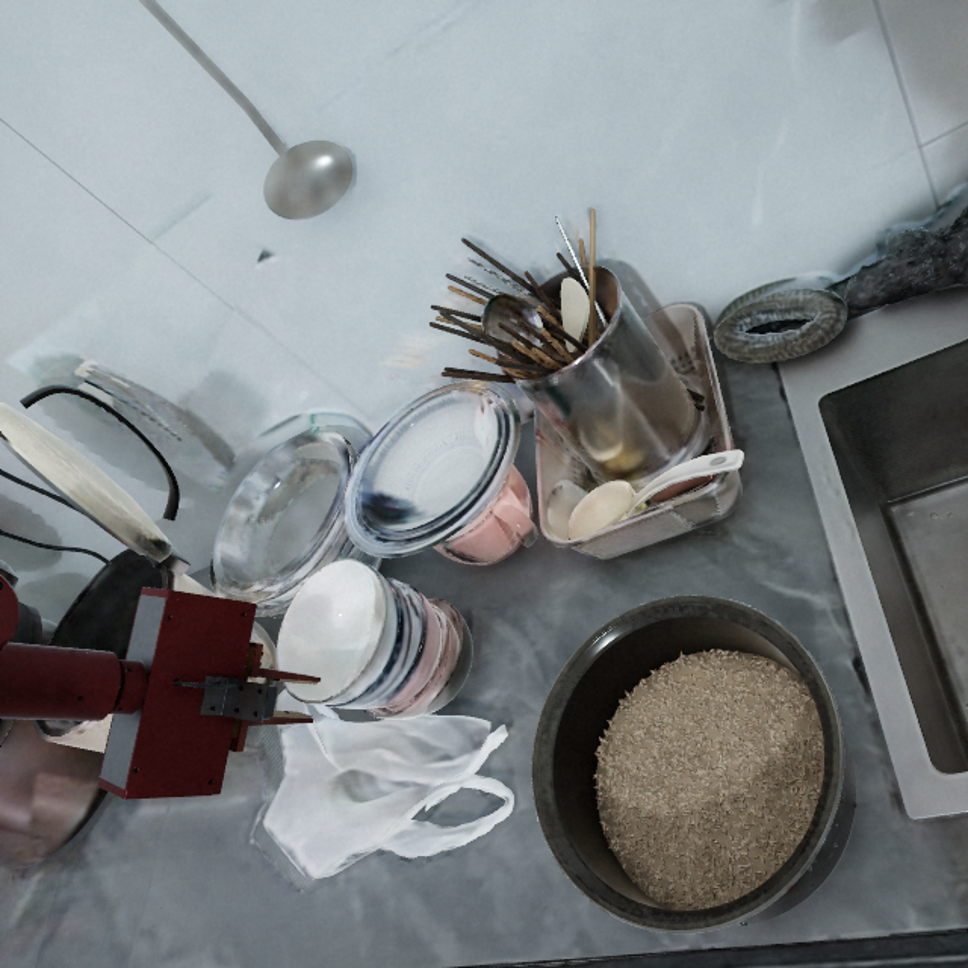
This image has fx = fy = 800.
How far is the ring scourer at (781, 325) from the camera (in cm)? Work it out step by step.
Real size: about 11.8 cm
Edge pixels: (716, 344), (846, 307)
Size in the image = sqrt((846 - 716)^2 + (344 - 307)^2) = 135 px
Depth = focal length * real size / size in the image = 800 * 11.8 / 135 = 69.9 cm
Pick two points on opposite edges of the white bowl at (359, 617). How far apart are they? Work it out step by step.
Real size: about 12.9 cm
Edge pixels: (304, 702), (372, 566)
Size in the image = sqrt((372 - 304)^2 + (702 - 566)^2) = 152 px
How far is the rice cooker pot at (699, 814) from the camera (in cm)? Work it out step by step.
Real size: about 20.7 cm
Edge pixels: (656, 599), (722, 928)
Size in the image = sqrt((722 - 656)^2 + (928 - 599)^2) = 336 px
Depth = focal length * real size / size in the image = 800 * 20.7 / 336 = 49.3 cm
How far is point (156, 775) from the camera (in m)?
0.56
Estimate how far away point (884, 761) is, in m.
0.53
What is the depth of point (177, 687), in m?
0.57
